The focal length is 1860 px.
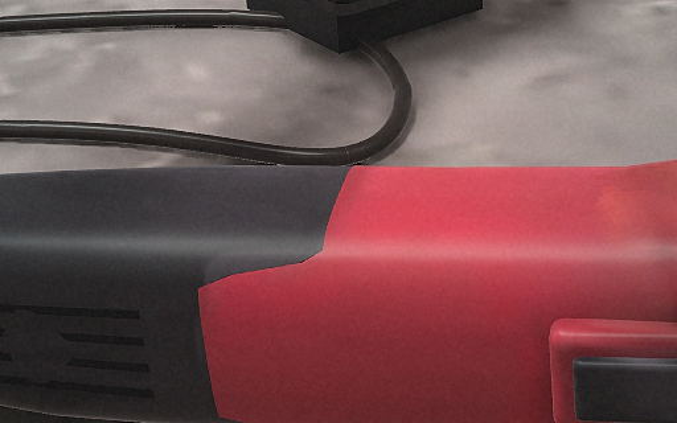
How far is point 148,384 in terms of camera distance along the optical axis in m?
0.412

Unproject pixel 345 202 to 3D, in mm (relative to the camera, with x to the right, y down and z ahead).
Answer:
(2, -2, 402)

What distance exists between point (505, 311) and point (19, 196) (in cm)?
11.7

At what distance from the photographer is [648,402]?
376 millimetres

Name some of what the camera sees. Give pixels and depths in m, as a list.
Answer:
- black cable (69, 128): 0.572 m

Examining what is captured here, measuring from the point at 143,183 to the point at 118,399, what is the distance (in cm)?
4.9

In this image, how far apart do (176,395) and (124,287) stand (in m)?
0.028

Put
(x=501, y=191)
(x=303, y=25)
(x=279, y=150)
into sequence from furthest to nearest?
(x=303, y=25)
(x=279, y=150)
(x=501, y=191)

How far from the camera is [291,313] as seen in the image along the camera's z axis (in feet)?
1.292

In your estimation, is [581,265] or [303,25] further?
[303,25]

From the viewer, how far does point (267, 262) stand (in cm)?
39.4

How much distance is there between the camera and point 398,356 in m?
0.393

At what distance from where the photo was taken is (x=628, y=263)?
1.235 ft

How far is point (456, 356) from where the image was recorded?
1.278 feet

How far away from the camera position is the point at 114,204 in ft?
1.360

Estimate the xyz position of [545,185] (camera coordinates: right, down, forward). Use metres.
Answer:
(0.044, -0.006, 0.399)

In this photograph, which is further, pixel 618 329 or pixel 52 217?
pixel 52 217

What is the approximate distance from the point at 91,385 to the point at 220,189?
0.052 metres
